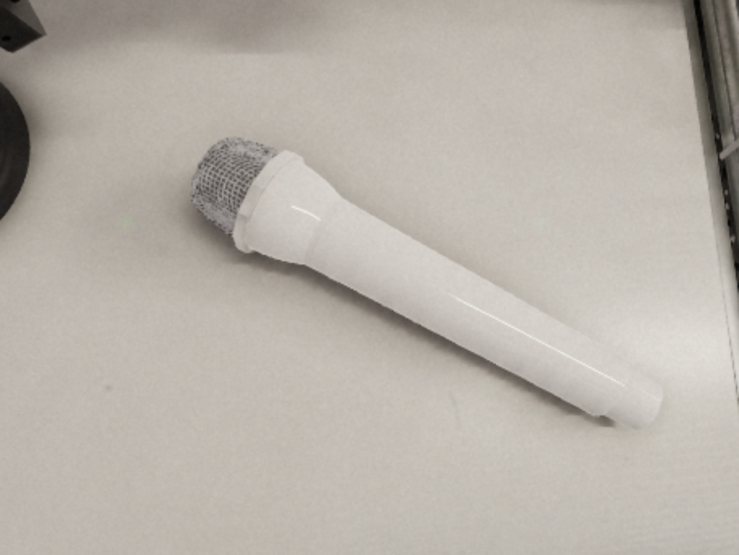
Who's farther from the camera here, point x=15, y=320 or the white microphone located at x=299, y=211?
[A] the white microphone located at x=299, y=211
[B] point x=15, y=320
B
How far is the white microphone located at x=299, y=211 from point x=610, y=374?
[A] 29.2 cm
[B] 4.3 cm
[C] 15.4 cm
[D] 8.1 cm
C
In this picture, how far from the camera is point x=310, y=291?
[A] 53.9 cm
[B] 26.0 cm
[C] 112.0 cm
B
